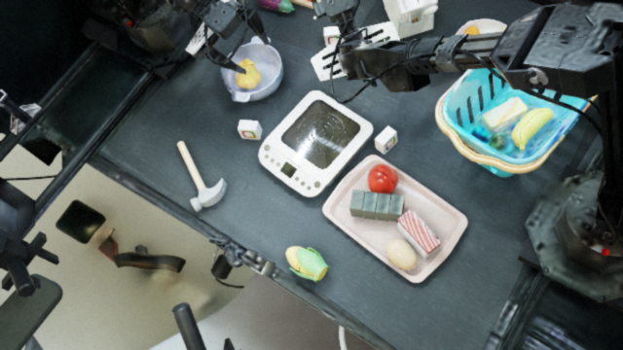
The estimated depth of the yellow food at x=521, y=136 from the camera is 99.5 cm.
In camera coordinates, the surface at x=485, y=202 has a depth of 98.8 cm.
The z-distance from the camera to the white stove at x=313, y=123 is 107.1 cm.
The Euclidean distance from the white stove at x=313, y=123 to the toy egg at x=398, y=253 measures 29.7 cm.
Comparing the surface at x=317, y=8 and the surface at x=147, y=146, the smaller distance from the camera belongs to the surface at x=317, y=8.
